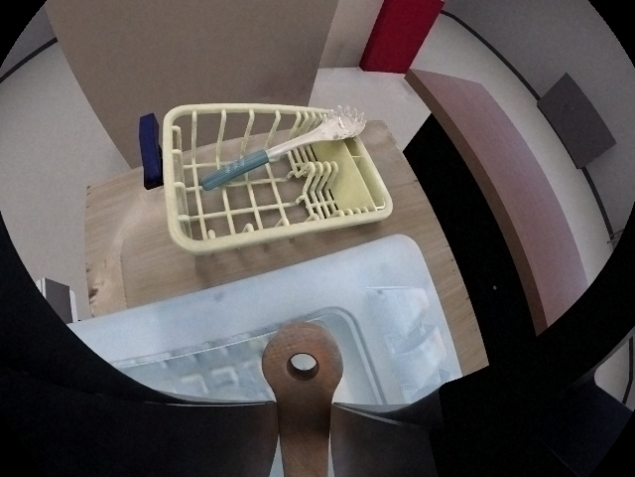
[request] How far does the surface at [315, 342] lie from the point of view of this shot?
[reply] approximately 7.0 centimetres
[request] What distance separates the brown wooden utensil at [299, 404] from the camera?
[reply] approximately 6.8 centimetres
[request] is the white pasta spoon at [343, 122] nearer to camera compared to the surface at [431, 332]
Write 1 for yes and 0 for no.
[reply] 0
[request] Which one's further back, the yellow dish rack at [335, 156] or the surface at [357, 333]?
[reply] the yellow dish rack at [335, 156]
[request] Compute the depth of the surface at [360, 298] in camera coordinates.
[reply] approximately 13.7 centimetres
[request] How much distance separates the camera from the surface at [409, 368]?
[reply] approximately 11.6 centimetres
